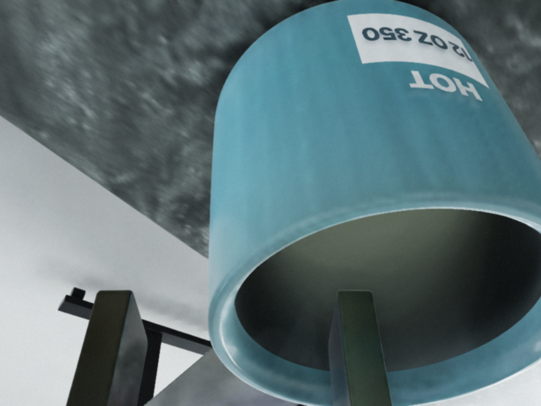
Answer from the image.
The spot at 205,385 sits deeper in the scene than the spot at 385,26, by 0.459 m.
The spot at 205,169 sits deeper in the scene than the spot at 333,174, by 0.099 m.
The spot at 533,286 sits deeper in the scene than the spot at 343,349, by 0.025 m.
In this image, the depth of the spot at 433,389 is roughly 0.134 m.
